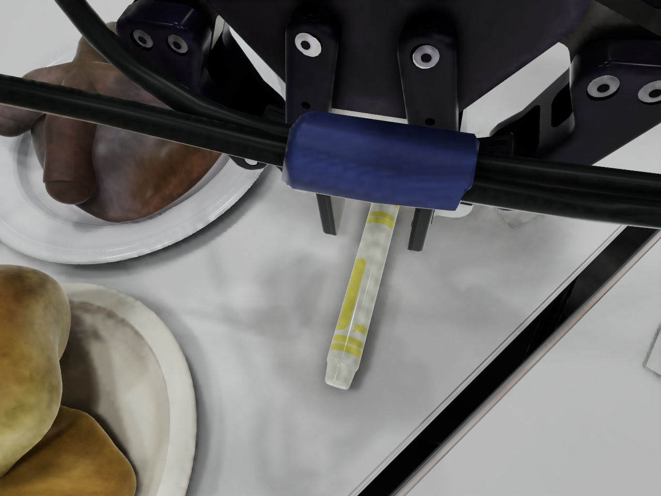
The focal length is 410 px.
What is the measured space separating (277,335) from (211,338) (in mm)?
32

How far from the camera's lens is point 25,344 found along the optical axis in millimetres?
131

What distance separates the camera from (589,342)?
184 mm

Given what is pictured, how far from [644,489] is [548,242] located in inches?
4.26

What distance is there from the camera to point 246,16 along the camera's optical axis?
9.5 cm

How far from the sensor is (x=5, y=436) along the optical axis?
0.401 feet

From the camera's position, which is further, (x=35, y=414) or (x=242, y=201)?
(x=242, y=201)

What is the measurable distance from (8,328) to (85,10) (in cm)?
10.9

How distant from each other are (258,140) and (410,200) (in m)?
0.02

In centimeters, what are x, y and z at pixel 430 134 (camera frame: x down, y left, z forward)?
(-1.7, -1.5, 6.0)

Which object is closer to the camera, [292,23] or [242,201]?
[292,23]

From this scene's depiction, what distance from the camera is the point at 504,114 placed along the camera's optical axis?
0.812ft

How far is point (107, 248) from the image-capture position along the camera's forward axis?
21.0 cm

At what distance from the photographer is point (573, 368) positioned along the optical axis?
17.9cm

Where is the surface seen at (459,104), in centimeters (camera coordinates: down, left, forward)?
(-3.6, -3.3, 10.3)

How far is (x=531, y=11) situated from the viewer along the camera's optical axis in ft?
0.26

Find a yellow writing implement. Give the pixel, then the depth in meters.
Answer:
(356, 322), 0.180 meters

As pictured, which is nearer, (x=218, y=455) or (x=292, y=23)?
(x=292, y=23)
